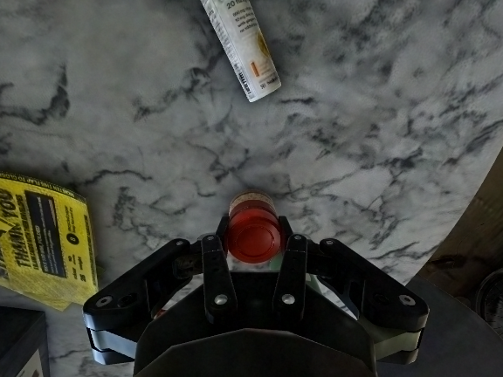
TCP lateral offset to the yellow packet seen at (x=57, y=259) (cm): left by 20.4
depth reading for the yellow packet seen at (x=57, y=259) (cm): 20.8
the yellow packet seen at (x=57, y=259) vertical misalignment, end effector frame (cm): down by 4.7
